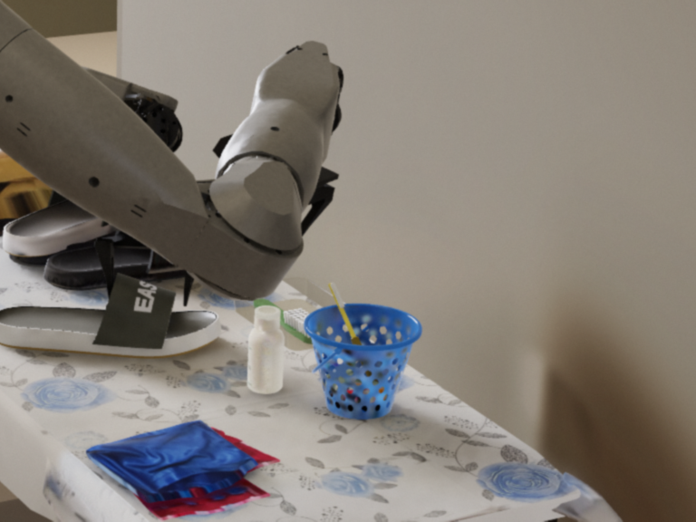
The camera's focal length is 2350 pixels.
Looking at this photo, is the surface at 105,180 or the white bottle @ 266,358 farther from where the picture was taken?
Answer: white bottle @ 266,358
Could you estimate how far the blue basket @ 382,358 is from the camera? Answer in m.
Answer: 2.73
The surface at 258,456 vs the surface at 206,220: how much deeper into the scene is the first? Answer in m.
Answer: 0.39
dist the blue cloth @ 201,467 to the surface at 258,456? Answer in m.
Answer: 0.09
what depth is the blue cloth @ 201,467 at
Answer in m.
Answer: 2.59
depth of the surface at 379,374
Answer in m.
Answer: 2.74
